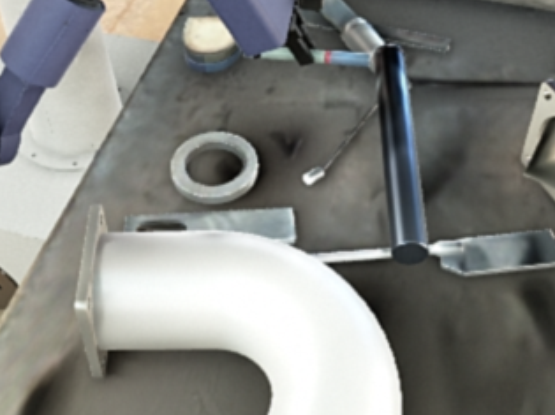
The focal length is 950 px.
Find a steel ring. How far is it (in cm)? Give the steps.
Position in the image: (238, 145)
Edges: (170, 167), (257, 167)
Size in the image = 257 - 170 = 87 px
Physical size: about 8.7 cm
Distance from the camera = focal length * physical size / size in the image = 950 * 8.7 / 87 = 95.0 cm
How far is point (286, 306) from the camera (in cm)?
73.0
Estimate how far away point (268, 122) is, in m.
1.007
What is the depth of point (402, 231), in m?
0.776
